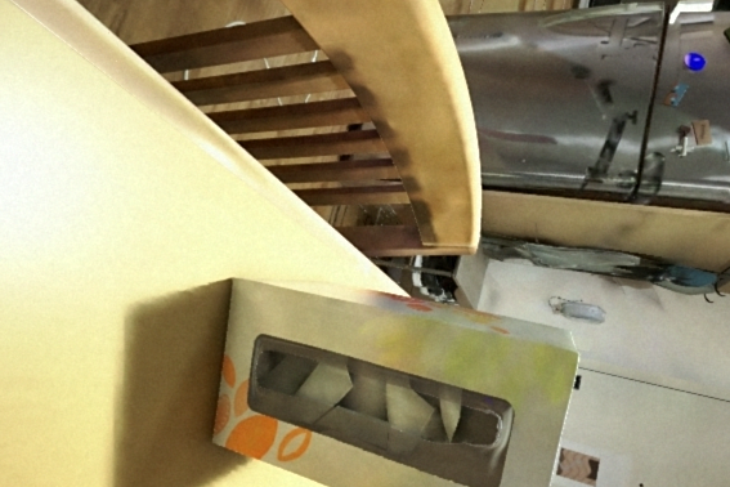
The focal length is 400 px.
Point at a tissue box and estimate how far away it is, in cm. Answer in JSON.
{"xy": [326, 352], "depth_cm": 25.3}
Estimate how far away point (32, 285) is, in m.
0.172
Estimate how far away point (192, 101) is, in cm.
36.5
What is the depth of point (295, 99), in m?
1.431
